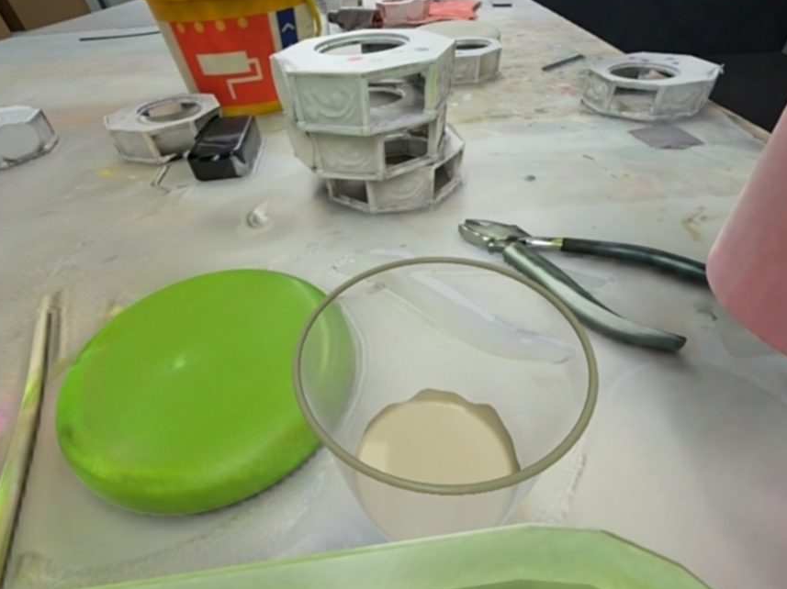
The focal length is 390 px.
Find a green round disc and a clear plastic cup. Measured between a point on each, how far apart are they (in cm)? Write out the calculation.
Green round disc: at (133, 417), depth ≈ 16.9 cm
Clear plastic cup: at (450, 438), depth ≈ 17.3 cm
Gap in the image plane ≈ 14.0 cm
Depth gap = 17.3 - 16.9 = 0.4 cm
Distance = sqrt(gap in the image plane^2 + depth gap^2) = sqrt(14.0^2 + 0.4^2) = 14.0 cm
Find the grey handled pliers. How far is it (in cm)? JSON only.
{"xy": [588, 305], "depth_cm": 21.1}
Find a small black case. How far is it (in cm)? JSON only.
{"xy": [211, 161], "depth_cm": 36.1}
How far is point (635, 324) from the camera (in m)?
0.199
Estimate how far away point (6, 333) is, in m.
0.244
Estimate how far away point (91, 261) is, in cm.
29.4
